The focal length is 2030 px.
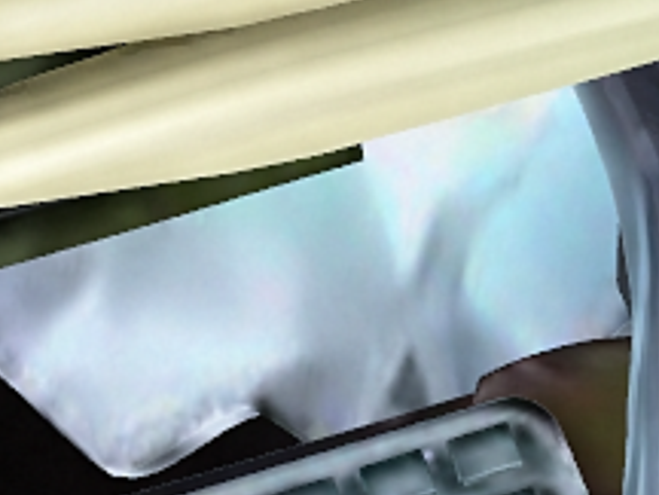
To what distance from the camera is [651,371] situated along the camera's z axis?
1.086ft

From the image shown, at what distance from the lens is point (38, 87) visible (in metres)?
0.175

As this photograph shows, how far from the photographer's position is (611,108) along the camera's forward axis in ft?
1.131

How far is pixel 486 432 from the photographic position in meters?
0.456

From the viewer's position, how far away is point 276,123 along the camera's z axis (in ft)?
0.573

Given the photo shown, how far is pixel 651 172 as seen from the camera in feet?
1.099

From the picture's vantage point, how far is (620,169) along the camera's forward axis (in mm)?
348

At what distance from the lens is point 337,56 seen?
0.570 feet

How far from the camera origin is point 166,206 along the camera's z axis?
0.661ft
